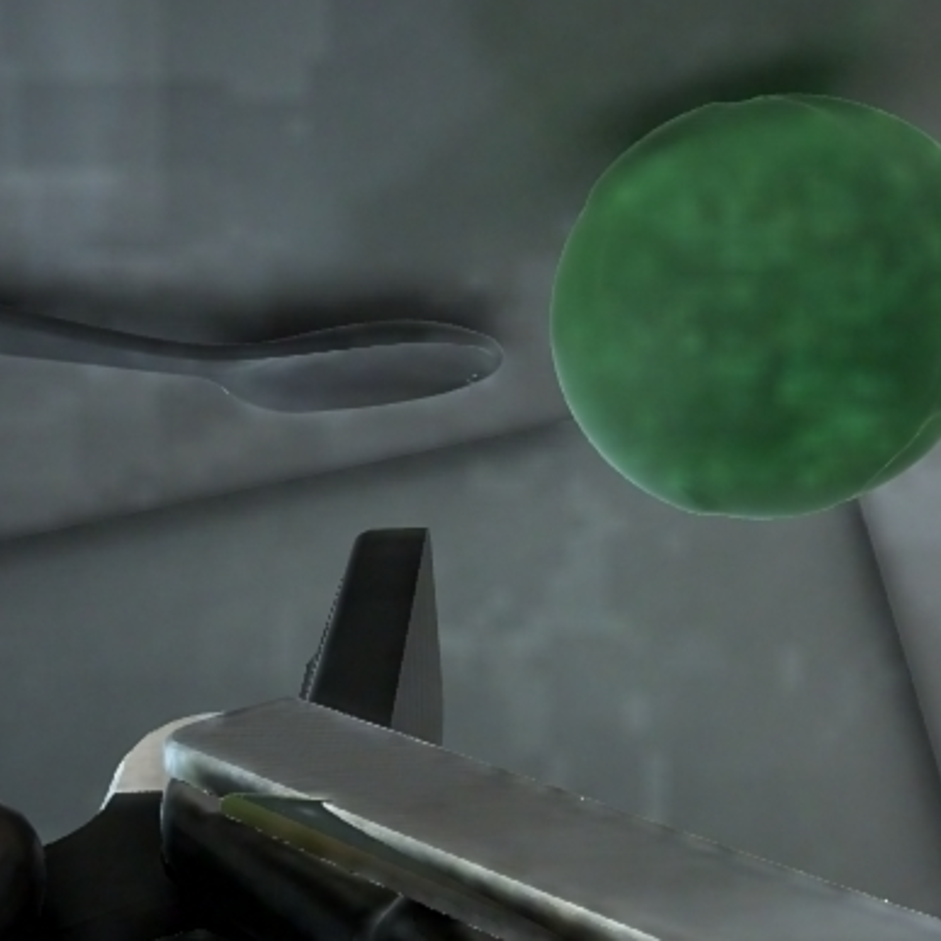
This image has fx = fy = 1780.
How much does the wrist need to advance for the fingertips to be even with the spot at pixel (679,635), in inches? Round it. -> 9 in.
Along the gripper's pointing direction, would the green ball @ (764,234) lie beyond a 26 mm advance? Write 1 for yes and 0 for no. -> 1
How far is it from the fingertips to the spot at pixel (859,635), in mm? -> 284 mm.
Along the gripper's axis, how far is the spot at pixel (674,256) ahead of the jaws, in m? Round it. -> 0.05 m.
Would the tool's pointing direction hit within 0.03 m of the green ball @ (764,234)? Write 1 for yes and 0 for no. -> 1
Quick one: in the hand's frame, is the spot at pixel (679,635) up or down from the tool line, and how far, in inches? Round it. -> 5 in down.
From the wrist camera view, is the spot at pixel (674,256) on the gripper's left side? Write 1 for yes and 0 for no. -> 1
